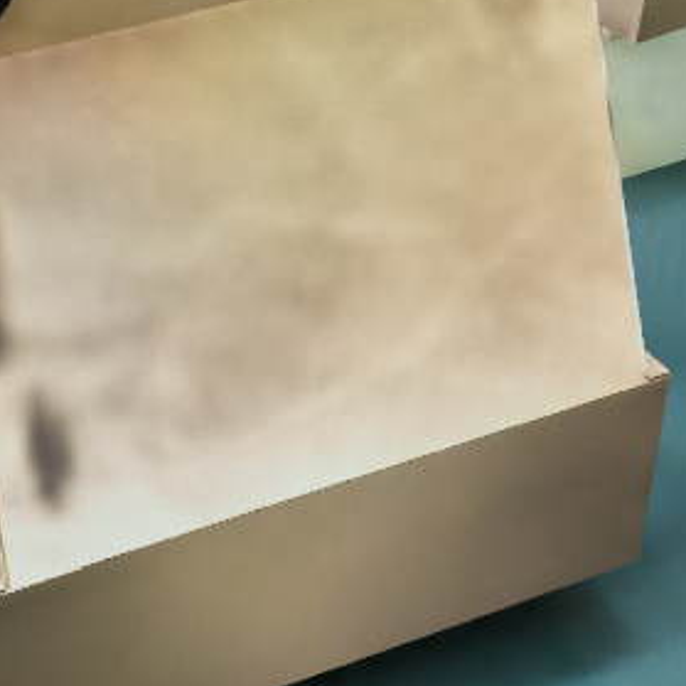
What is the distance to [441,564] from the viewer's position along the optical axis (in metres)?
0.856

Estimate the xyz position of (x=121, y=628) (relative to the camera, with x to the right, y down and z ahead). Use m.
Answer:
(-0.048, 0.062, 0.802)

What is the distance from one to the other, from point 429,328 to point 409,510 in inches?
1.69

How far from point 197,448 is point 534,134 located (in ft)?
0.365

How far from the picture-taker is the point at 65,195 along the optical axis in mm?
772

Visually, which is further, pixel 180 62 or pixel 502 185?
pixel 502 185

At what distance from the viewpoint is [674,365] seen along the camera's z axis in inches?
39.58

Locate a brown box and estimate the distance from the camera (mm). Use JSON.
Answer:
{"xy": [79, 507], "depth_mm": 783}

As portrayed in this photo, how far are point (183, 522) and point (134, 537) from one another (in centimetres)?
1.3

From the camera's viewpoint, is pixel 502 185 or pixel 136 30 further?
pixel 502 185

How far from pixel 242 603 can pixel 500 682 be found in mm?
85

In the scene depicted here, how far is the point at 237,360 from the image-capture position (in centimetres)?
80.1

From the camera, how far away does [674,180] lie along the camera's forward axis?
1.088 metres

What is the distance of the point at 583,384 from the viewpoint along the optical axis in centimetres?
85.5

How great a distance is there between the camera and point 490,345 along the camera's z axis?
0.839 metres

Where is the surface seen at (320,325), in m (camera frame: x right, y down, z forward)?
(-0.005, -0.004, 0.812)

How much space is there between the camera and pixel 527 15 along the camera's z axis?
0.834 m
